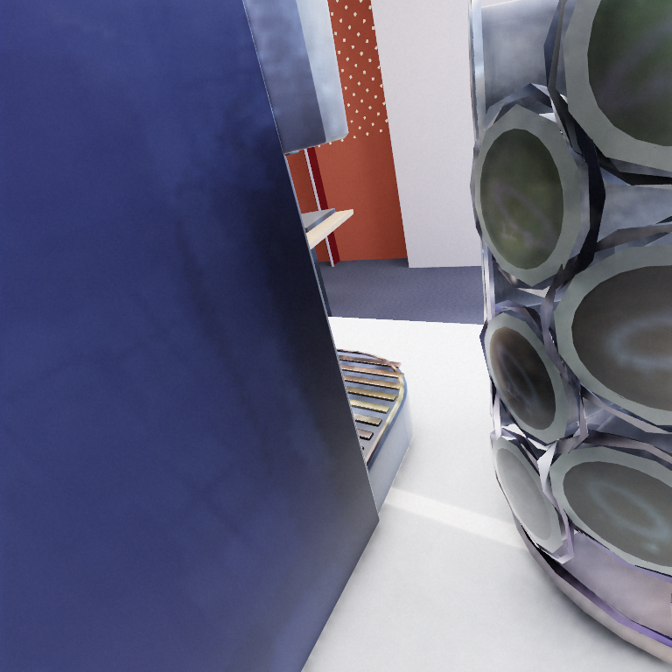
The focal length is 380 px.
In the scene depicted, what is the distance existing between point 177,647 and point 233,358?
8.8 centimetres

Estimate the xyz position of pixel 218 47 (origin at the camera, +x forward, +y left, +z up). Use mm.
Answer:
(112, 34, 84)

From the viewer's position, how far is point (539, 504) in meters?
0.154

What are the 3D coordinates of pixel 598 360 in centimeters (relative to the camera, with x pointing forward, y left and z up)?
(10.4, -7.1, -0.7)

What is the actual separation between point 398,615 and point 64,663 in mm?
145

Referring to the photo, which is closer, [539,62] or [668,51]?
[668,51]

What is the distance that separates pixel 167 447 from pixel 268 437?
0.041m

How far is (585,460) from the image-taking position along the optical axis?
0.402ft

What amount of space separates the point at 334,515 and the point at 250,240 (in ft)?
0.443

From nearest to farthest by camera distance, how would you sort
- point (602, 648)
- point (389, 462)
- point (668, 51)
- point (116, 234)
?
point (668, 51) → point (116, 234) → point (602, 648) → point (389, 462)

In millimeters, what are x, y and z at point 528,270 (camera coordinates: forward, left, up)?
(115, -58, 20)

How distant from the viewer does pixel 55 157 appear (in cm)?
8.1

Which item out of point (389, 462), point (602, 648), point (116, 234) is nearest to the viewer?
point (116, 234)

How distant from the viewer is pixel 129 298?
0.315 feet

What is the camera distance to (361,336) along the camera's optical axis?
0.444 metres

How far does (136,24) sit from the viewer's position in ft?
0.304

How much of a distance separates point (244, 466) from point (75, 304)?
7.5 cm

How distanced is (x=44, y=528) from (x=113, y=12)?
4.63 inches

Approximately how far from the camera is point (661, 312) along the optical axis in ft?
0.289

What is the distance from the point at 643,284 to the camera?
8.8 cm

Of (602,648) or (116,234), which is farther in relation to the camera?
(602,648)

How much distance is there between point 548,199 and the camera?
0.322ft

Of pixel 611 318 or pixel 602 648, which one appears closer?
pixel 611 318
